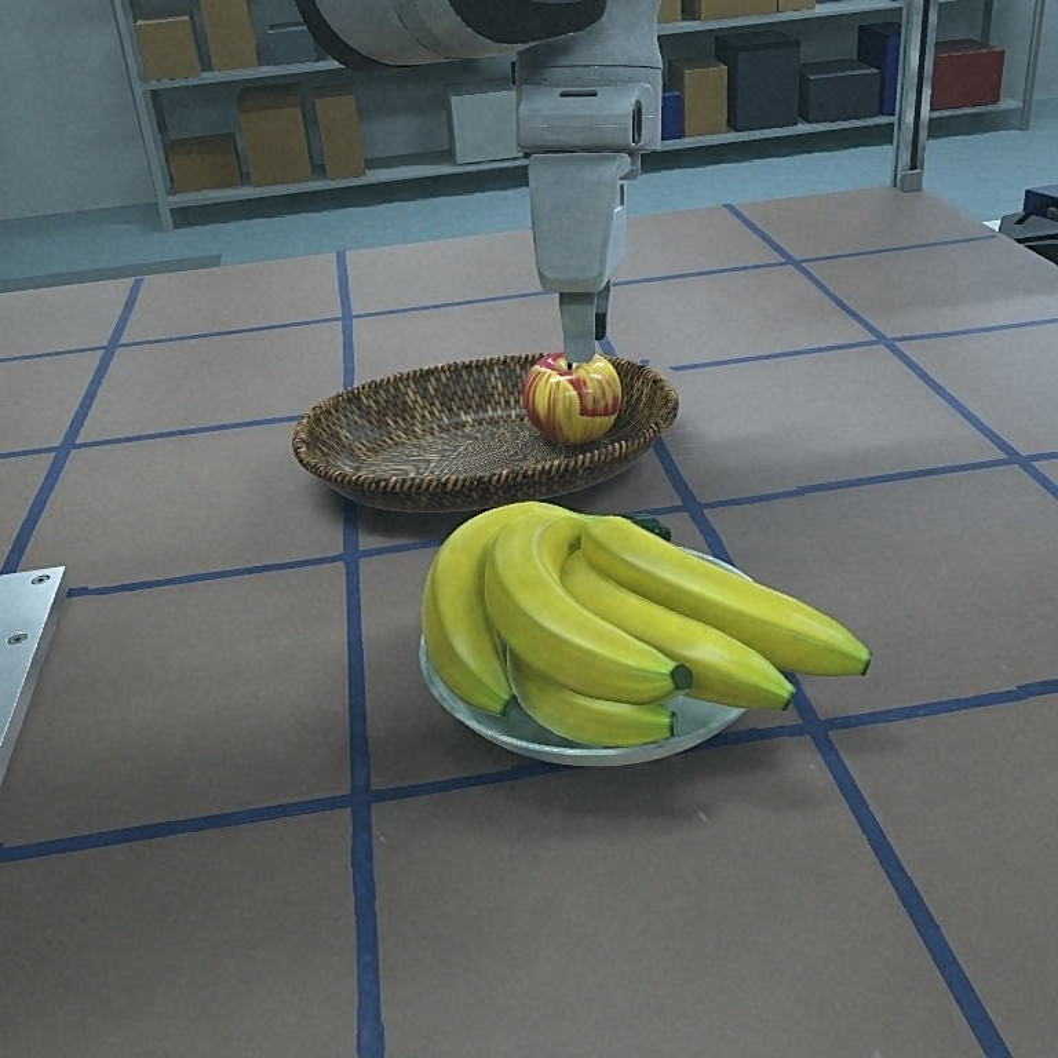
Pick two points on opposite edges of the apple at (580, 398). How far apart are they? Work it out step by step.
True span: about 7.5 cm
Endpoints: (522, 394), (619, 402)
Span in pixels = sqrt((619 - 522)^2 + (402 - 394)^2) = 97 px
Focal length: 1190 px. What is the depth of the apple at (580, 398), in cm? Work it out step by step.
Depth = focal length * true span / span in pixels = 1190 * 7.5 / 97 = 92.0 cm
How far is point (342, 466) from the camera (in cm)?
91.5
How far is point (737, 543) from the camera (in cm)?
78.9
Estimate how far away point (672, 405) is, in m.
0.877
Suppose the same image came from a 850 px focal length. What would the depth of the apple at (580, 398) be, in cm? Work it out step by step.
Depth = focal length * true span / span in pixels = 850 * 7.5 / 97 = 65.7 cm
